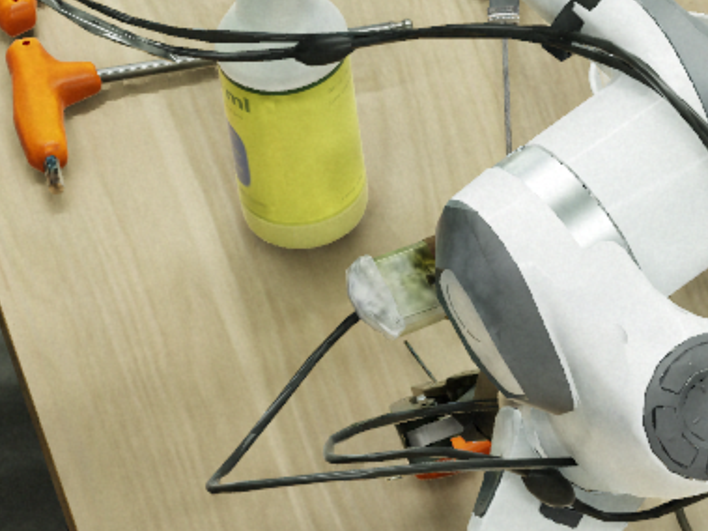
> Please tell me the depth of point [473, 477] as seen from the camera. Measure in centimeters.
348 cm.
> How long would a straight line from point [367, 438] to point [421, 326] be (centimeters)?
Best guess: 22 cm.
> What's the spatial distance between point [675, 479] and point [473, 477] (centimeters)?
It's about 34 cm.
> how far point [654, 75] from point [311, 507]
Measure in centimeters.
Best guess: 40 cm.
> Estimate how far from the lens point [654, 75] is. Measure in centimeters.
Approximately 317 cm.
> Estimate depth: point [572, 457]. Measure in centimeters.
Estimated at 323 cm.
